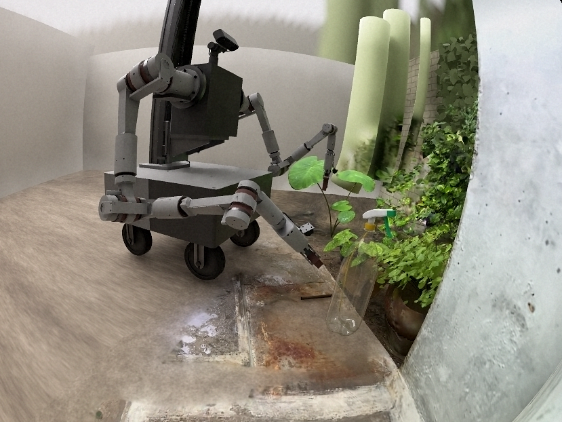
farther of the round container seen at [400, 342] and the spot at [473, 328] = the round container seen at [400, 342]
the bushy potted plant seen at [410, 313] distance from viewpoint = 67.6 cm
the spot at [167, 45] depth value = 88.4 cm
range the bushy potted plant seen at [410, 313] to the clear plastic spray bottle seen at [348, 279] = 24.2 cm
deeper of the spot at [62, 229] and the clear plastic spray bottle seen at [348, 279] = the spot at [62, 229]
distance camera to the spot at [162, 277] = 91.7 cm
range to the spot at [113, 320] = 62.6 cm
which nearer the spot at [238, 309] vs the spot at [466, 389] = the spot at [466, 389]
